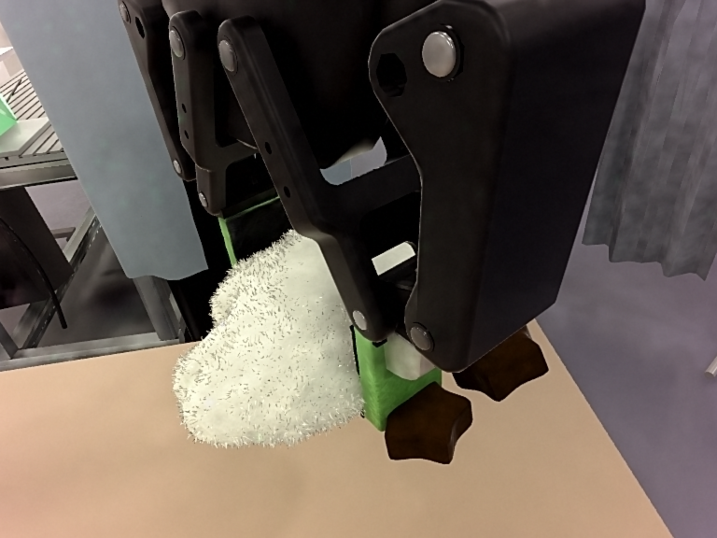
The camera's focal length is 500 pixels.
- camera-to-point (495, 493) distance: 22cm
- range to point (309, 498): 23cm
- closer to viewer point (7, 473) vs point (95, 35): Point (7, 473)
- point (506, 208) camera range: 7cm
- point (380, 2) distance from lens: 7cm
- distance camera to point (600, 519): 21cm
